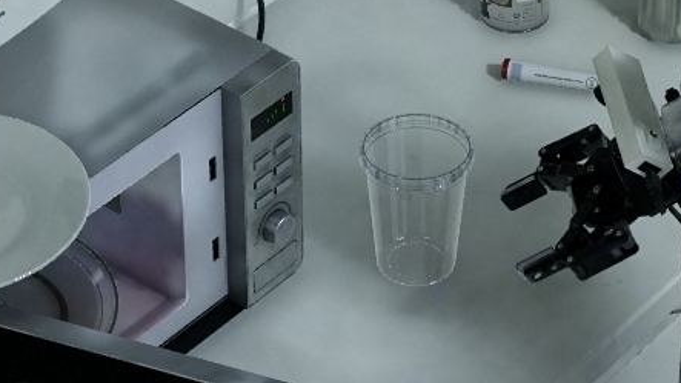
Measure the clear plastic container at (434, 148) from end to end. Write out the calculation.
Real size ~ 15.6 cm
Opposite edges: (416, 113), (416, 285)
Size in the image = 285 - 113 = 172 px
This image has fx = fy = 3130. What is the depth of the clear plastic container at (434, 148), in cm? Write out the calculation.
Depth = focal length * real size / size in the image = 3130 * 15.6 / 172 = 283.9 cm
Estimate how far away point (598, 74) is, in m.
2.63
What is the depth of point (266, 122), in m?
2.72
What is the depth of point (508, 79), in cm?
309.5
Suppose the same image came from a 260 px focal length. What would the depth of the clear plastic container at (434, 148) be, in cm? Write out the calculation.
Depth = focal length * real size / size in the image = 260 * 15.6 / 172 = 23.6 cm
